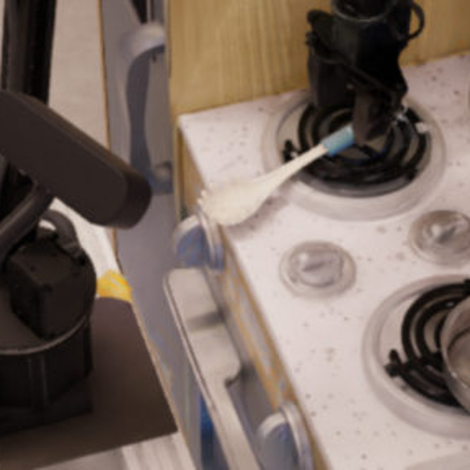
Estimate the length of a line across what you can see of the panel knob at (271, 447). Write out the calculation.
Physical size ≈ 3.0 cm
Endpoints: (256, 452), (296, 439)
Size in pixels = √((296 - 256)² + (452 - 439)²) = 42 px
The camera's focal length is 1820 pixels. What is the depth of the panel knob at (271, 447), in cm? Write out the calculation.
Depth = focal length × physical size / size in pixels = 1820 × 3.0 / 42 = 130.0 cm
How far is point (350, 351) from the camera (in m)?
1.219
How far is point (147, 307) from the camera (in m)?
1.822
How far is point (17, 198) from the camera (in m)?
1.038
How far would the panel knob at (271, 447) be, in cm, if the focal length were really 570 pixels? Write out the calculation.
Depth = focal length × physical size / size in pixels = 570 × 3.0 / 42 = 40.7 cm
